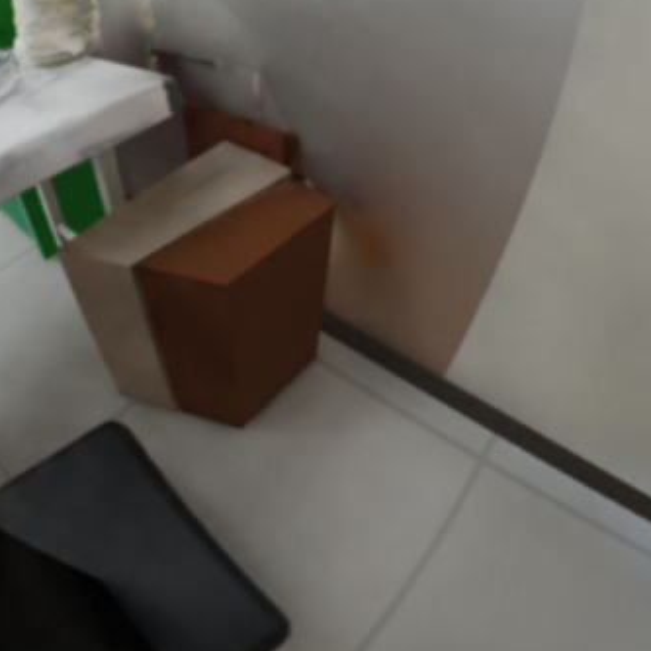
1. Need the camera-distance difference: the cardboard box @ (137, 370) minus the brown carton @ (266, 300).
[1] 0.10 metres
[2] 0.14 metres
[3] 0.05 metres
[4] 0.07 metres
[2]
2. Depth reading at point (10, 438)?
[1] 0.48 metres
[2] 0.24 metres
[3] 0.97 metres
[3]
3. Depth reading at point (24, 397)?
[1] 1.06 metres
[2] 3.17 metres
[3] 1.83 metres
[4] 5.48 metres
[1]
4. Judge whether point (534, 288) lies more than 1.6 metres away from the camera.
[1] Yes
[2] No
[2]
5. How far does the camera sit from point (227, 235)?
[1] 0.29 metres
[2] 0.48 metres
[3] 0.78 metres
[3]
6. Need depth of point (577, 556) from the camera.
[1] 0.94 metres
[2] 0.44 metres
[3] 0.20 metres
[1]
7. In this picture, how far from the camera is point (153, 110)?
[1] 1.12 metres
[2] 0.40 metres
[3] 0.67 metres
[3]
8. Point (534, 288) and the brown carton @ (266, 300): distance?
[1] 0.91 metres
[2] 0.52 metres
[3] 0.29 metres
[2]
